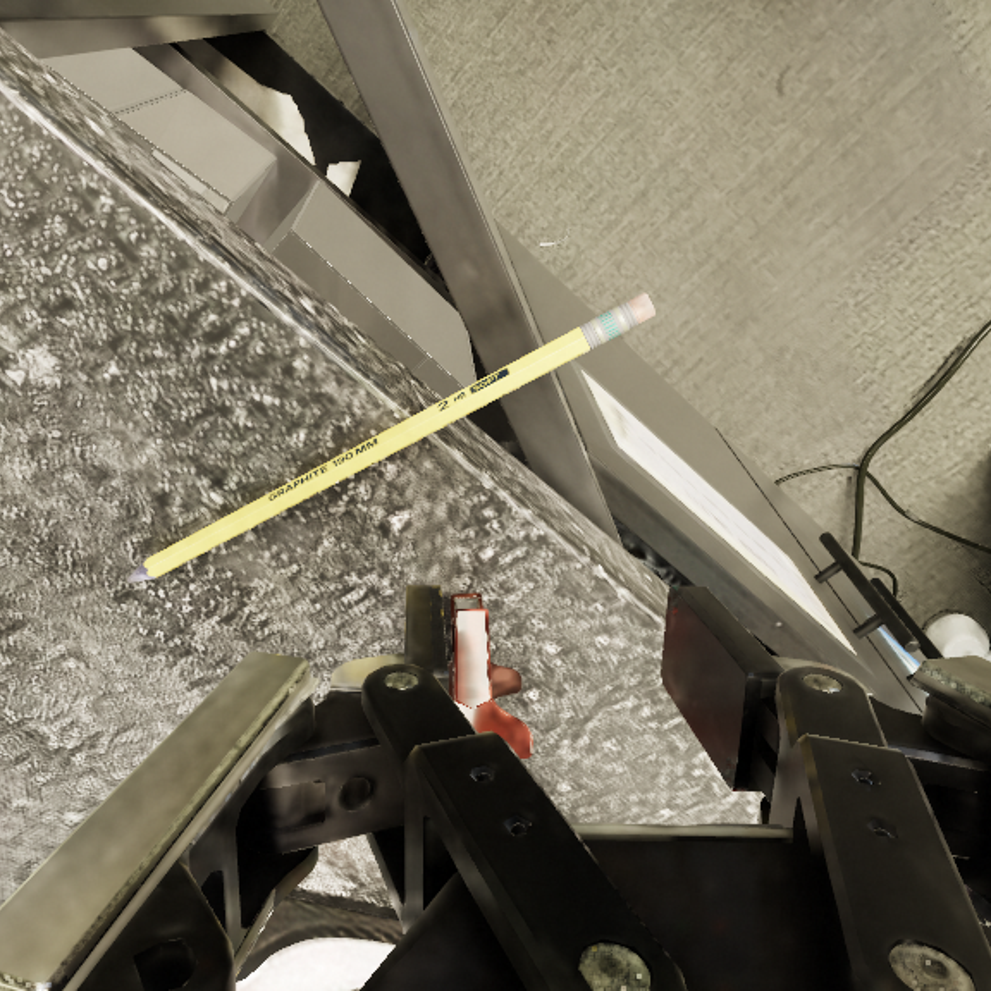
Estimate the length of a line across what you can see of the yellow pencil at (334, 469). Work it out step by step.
Actual span ≈ 18.3 cm
Endpoints: (127, 578), (651, 303)
Span in pixels = √((651 - 127)² + (578 - 303)²) = 592 px
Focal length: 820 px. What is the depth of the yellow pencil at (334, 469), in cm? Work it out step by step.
Depth = focal length × actual span / span in pixels = 820 × 18.3 / 592 = 25.3 cm
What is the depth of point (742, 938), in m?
0.077
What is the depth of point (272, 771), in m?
0.111
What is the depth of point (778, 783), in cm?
11.2
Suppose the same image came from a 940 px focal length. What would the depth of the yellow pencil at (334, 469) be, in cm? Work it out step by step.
Depth = focal length × actual span / span in pixels = 940 × 18.3 / 592 = 29.1 cm
